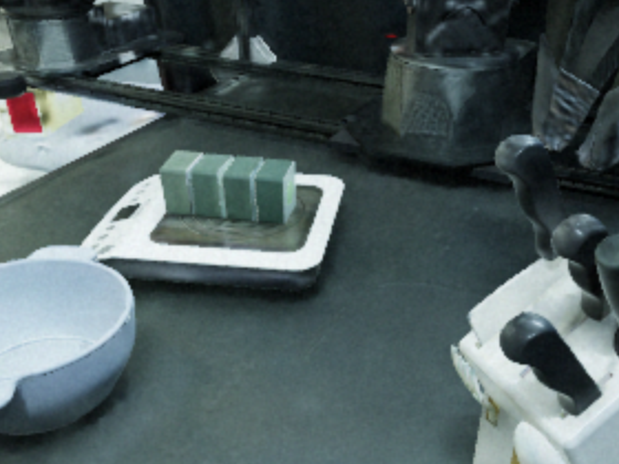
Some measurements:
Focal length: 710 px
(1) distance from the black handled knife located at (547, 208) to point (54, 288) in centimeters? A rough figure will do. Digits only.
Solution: 32
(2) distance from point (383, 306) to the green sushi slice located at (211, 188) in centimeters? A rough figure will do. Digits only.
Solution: 15
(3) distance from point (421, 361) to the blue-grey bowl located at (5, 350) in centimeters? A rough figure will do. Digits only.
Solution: 26
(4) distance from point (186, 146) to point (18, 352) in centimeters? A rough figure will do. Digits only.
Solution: 36
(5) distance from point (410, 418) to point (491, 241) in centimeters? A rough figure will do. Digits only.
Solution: 23
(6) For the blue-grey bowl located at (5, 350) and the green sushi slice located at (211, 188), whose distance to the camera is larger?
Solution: green sushi slice
